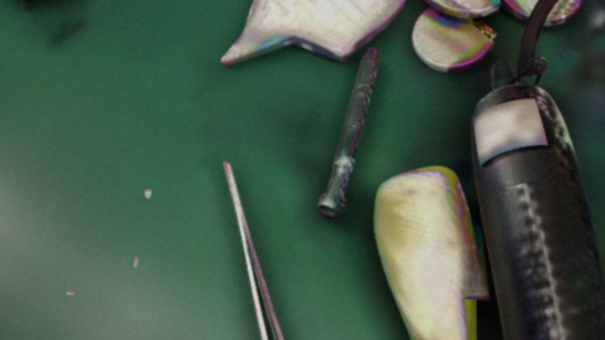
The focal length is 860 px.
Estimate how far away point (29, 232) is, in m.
0.32
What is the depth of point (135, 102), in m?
0.34
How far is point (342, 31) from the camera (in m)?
0.34
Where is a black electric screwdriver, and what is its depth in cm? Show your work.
Location: (529, 188)
Opposite edges: (497, 304), (604, 279)
Span in pixels = sqrt((604 - 497)**2 + (304 - 279)**2) = 110 px
Physical span ~ 3.4 cm
Depth = focal length * physical span / span in pixels = 860 * 3.4 / 110 = 26.6 cm
